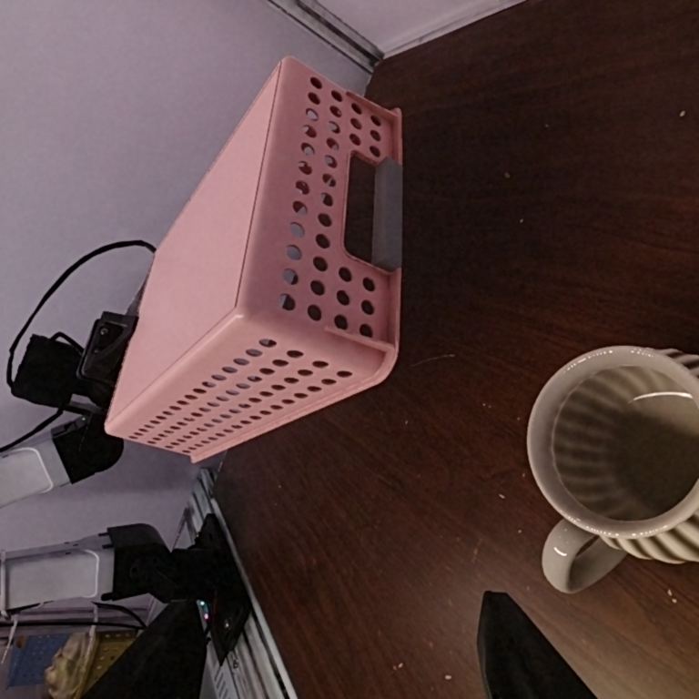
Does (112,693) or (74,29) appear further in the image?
(74,29)

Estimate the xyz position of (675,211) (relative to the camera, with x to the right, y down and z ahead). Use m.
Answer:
(0.202, -0.085, 0.301)

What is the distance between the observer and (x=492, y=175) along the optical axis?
0.45 m

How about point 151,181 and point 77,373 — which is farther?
point 151,181

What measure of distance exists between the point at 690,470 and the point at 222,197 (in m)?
0.31

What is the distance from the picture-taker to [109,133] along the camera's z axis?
65.8cm

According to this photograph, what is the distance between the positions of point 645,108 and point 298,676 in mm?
569

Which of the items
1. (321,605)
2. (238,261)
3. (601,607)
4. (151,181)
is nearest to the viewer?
(238,261)

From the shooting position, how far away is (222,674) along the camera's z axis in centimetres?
59.7

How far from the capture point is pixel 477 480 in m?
0.37

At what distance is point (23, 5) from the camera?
58.2 cm

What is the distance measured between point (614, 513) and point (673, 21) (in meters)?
0.33

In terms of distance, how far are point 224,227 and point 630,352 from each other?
0.23m

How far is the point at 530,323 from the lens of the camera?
0.37 metres

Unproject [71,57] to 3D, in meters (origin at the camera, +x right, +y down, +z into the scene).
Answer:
(-0.352, -0.369, 0.617)

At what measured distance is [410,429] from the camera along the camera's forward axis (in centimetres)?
44.4

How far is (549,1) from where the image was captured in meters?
0.45
